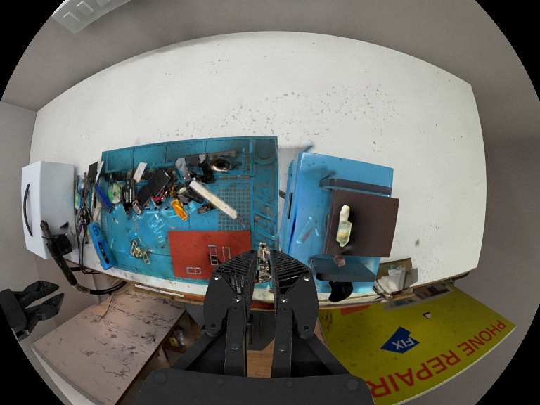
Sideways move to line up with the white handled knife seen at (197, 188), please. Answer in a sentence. Seen from the wrist camera, the white handled knife is offset from the fingertips by 0.133 m to the left.
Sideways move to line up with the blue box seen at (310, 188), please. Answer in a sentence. Seen from the wrist camera, the blue box seen at (310, 188) is offset from the fingertips by 0.062 m to the right.
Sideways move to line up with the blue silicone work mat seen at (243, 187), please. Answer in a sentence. Seen from the wrist camera, the blue silicone work mat seen at (243, 187) is offset from the fingertips by 0.044 m to the left.
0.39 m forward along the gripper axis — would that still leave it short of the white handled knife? No
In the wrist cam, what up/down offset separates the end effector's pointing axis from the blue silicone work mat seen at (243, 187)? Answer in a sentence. The up/down move of the end effector in its own frame that lines it up with the blue silicone work mat seen at (243, 187) is 0.012 m up.
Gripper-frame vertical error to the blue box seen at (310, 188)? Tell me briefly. It's 0.033 m up in the gripper's frame.
